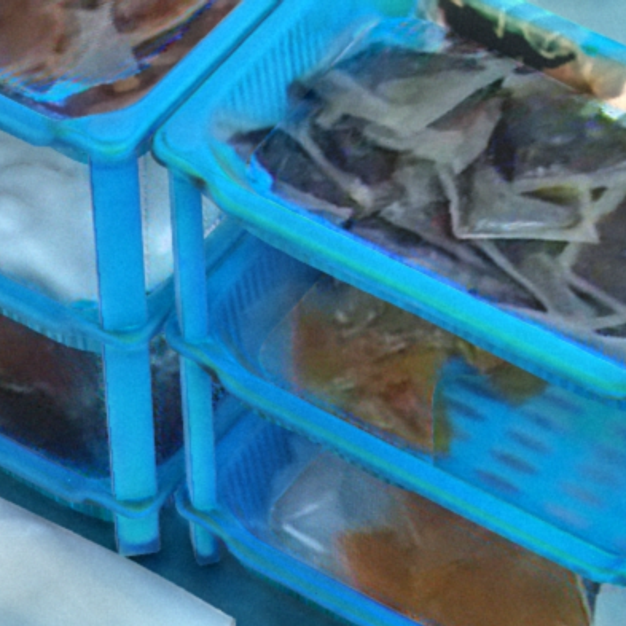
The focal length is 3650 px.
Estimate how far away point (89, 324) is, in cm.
182.4
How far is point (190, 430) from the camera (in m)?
1.870
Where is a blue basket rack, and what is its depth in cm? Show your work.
Position in the image: (563, 497)
Edge pixels: (348, 619), (574, 22)
Span in the image = √((574 - 348)² + (619 - 22)²) = 638 px
Real span ≈ 33.9 cm
Distance from the camera = focal length × real span / span in the image = 3650 × 33.9 / 638 = 193.9 cm
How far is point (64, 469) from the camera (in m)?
1.951
